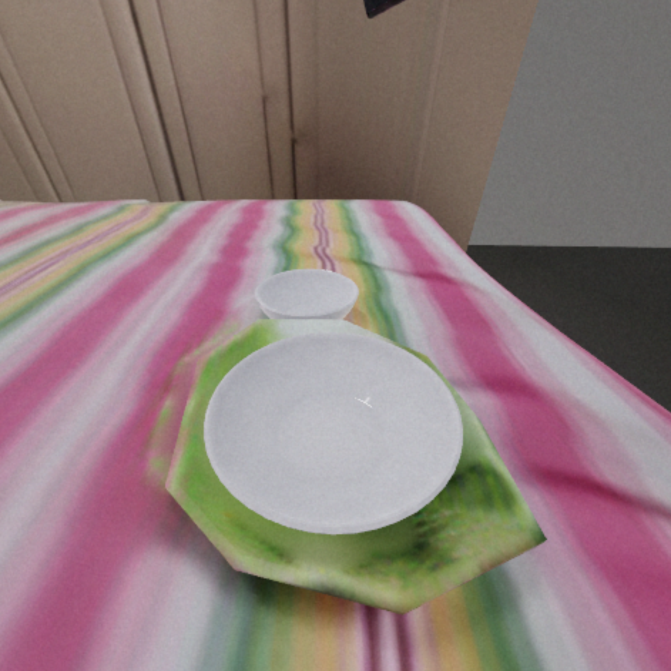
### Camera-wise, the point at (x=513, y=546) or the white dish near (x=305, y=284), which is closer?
The point at (x=513, y=546).

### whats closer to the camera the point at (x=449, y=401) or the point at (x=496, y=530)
The point at (x=496, y=530).

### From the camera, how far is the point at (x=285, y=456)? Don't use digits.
Ten centimetres.

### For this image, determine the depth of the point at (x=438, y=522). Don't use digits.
Eight centimetres.

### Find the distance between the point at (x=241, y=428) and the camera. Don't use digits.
Ten centimetres.

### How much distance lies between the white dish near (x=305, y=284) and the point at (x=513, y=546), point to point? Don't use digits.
Sixteen centimetres.

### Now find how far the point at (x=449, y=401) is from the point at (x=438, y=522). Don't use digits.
Four centimetres.

